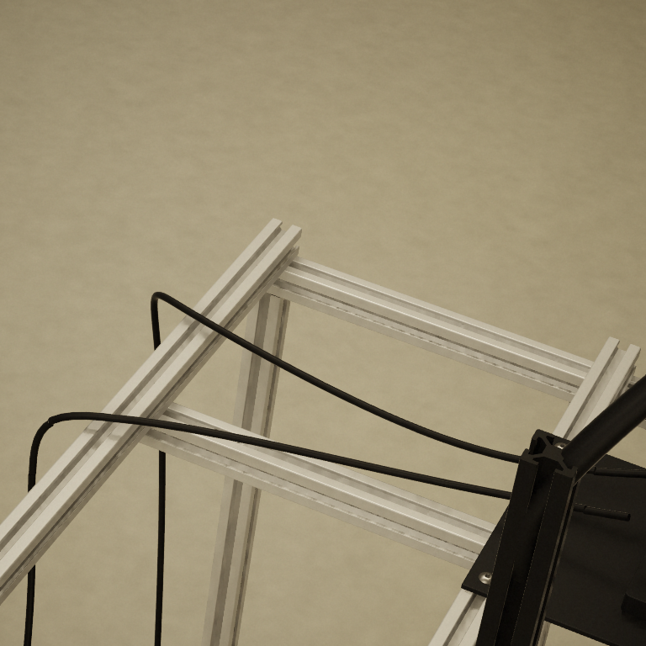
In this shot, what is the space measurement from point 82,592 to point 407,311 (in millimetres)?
820

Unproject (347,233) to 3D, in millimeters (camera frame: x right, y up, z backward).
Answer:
(29, 104, -2616)

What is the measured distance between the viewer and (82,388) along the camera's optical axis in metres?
2.32

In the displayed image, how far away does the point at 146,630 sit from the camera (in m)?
2.04

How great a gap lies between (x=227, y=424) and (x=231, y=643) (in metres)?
0.35

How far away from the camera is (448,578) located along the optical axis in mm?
2156

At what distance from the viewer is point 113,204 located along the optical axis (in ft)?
8.53

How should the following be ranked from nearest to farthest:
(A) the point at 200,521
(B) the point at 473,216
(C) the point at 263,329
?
(C) the point at 263,329 → (A) the point at 200,521 → (B) the point at 473,216

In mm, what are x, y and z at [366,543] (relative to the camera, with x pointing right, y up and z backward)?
(42, -213, -2181)

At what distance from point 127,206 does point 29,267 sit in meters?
0.17

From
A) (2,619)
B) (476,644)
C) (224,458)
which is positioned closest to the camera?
(476,644)

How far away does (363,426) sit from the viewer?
2.33 meters

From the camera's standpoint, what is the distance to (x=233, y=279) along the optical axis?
1.32m

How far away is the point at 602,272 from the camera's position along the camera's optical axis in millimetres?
2622

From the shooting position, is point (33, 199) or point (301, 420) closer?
point (301, 420)

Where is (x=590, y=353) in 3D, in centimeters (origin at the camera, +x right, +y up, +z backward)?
(29.3, -3.4, -248.6)

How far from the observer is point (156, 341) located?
4.319 feet

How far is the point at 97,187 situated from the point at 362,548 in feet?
2.15

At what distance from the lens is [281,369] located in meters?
2.39

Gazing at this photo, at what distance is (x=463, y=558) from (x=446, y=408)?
1183mm

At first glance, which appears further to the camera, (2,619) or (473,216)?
(473,216)

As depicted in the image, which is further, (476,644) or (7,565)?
(7,565)

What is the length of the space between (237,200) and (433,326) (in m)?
1.32
